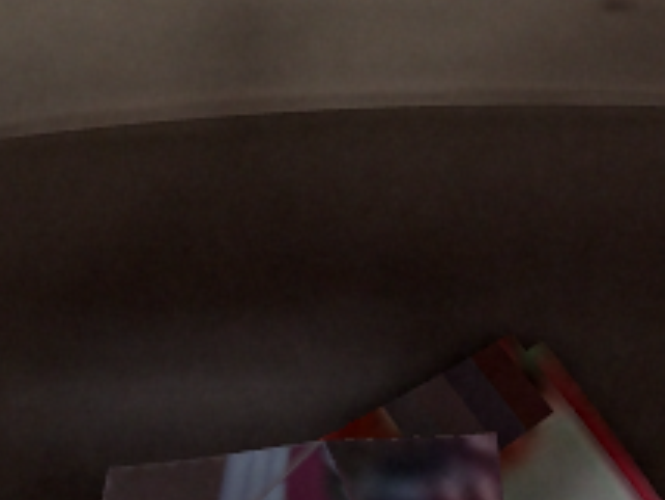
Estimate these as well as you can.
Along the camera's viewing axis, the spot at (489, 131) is 22 cm out.
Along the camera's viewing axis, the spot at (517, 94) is 24 cm out.
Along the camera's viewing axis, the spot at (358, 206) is 20 cm out.
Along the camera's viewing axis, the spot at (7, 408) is 15 cm out.
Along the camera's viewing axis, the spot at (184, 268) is 18 cm out.
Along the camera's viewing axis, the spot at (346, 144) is 21 cm out.
